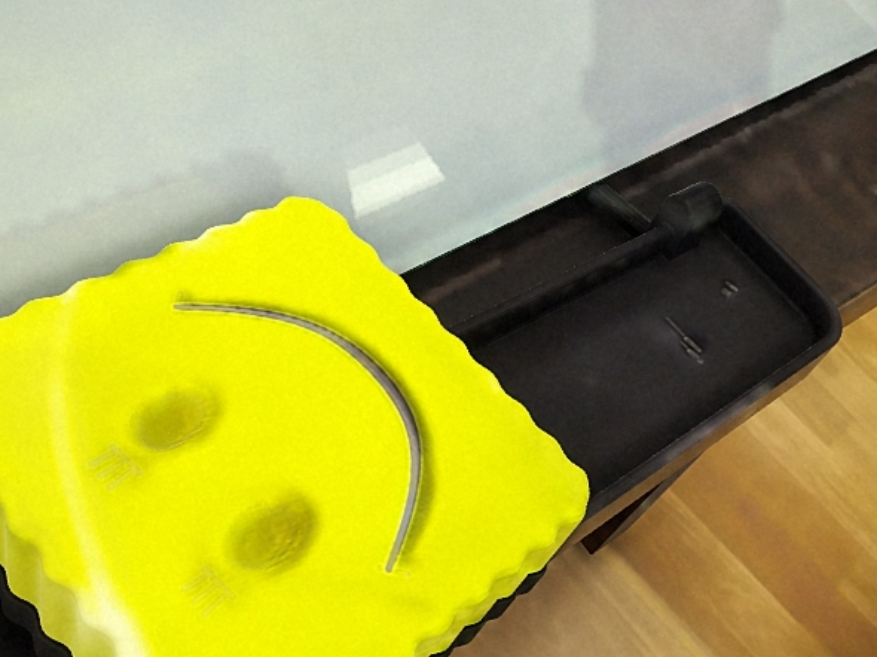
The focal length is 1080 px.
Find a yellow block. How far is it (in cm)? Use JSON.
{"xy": [312, 564], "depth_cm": 10.1}
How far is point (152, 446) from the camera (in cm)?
10.2
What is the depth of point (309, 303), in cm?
11.7
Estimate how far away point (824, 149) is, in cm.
23.0
